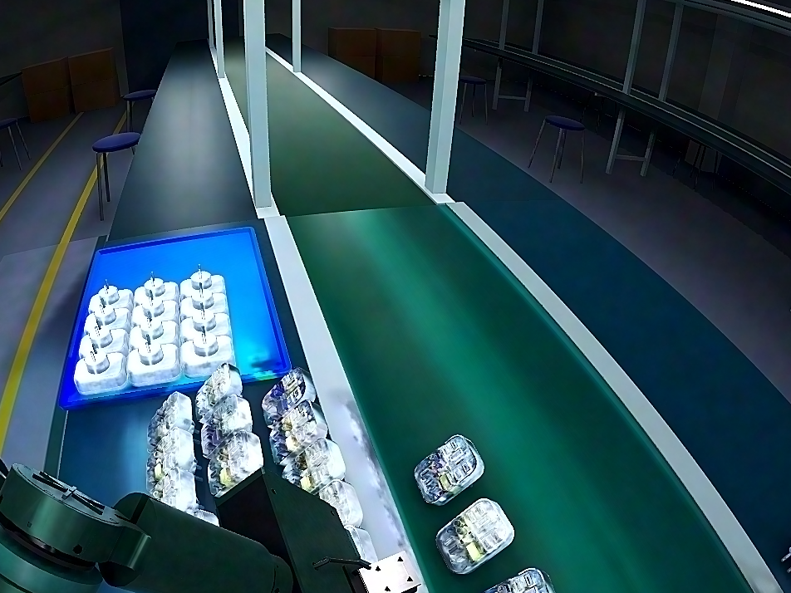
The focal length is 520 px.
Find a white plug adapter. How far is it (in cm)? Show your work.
Position in the image: (149, 365)
Endpoints: (149, 336), (156, 383)
Size in the image = √((156 - 149)² + (383 - 336)²) = 48 px
Real size ≈ 7.1 cm
Depth = focal length · real size / size in the image = 520 · 7.1 / 48 = 76.9 cm
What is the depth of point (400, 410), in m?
0.73
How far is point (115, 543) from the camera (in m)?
0.18
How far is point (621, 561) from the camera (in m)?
0.53
